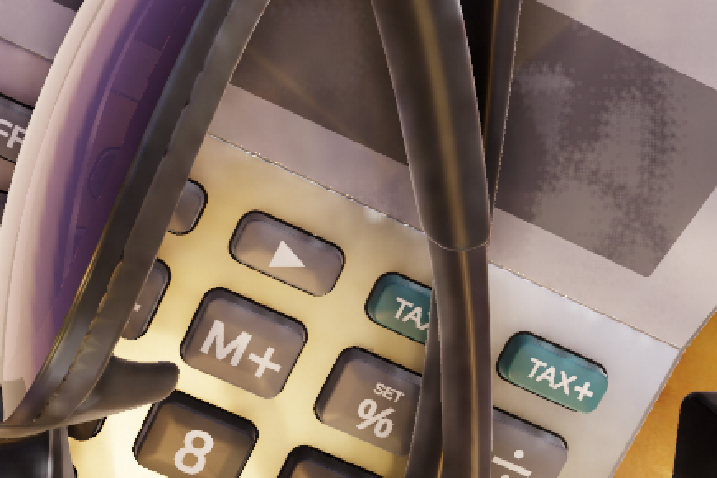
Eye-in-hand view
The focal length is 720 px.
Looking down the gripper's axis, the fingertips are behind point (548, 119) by 1.8cm.
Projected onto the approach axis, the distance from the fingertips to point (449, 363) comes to 0.5cm.
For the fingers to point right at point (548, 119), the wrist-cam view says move up.
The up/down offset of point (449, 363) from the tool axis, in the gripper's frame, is 0.6cm up.
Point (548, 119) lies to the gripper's right.
